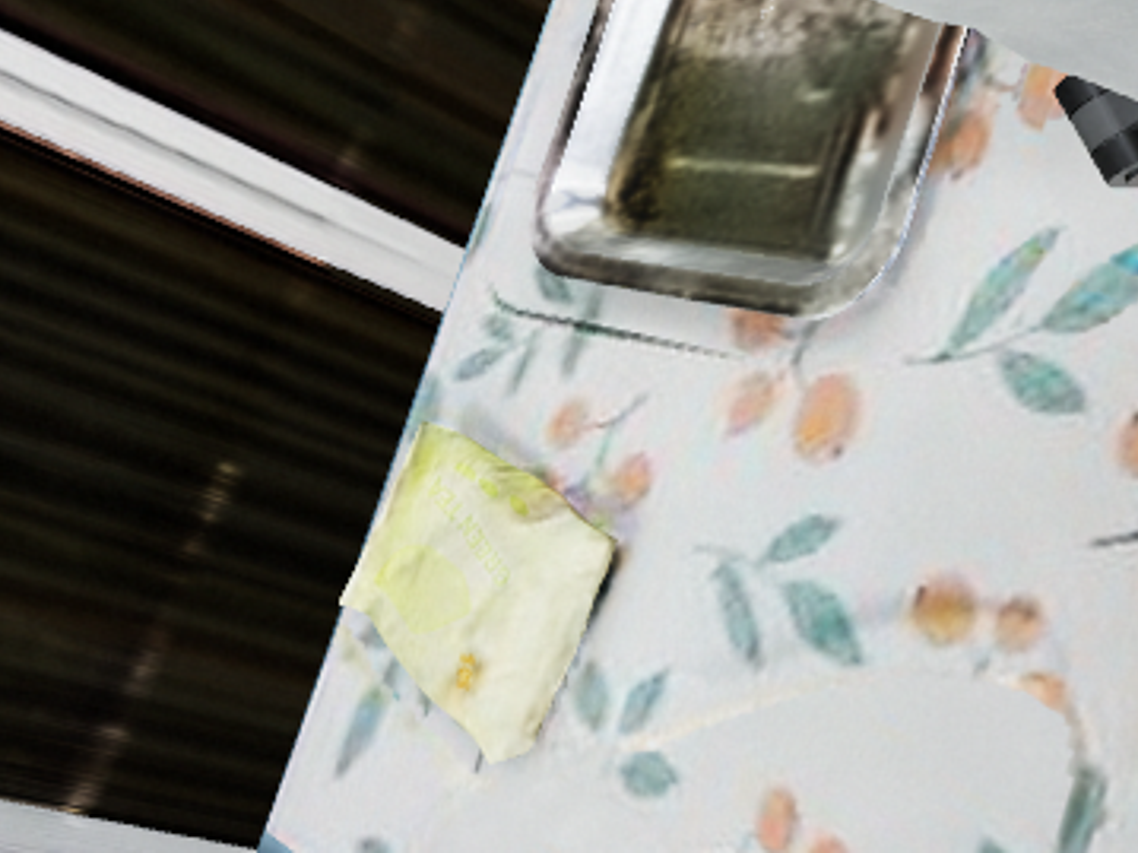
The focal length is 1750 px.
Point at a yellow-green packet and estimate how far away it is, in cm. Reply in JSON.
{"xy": [470, 569], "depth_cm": 65.3}
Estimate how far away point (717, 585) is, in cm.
57.6
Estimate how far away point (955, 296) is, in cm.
53.9
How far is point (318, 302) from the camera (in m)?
1.172
